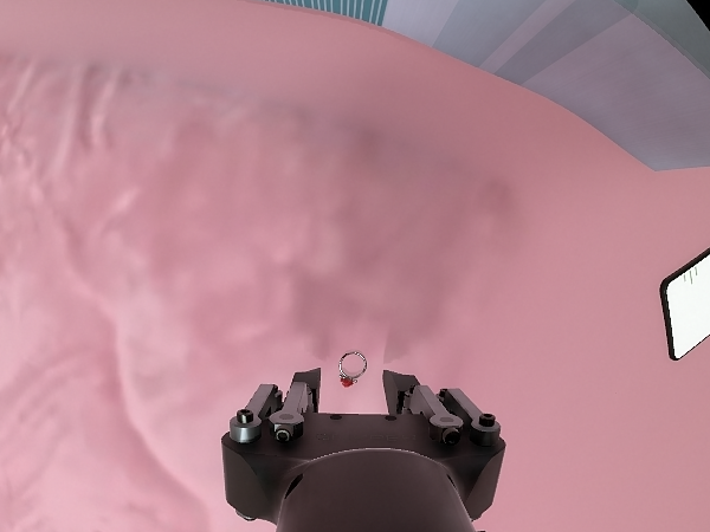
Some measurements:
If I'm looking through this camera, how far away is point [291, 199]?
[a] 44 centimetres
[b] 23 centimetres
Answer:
b
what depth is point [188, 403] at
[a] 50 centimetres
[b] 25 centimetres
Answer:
b
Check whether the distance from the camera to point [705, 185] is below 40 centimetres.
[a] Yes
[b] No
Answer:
a
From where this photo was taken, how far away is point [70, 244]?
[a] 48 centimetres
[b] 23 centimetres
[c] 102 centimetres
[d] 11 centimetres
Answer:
b
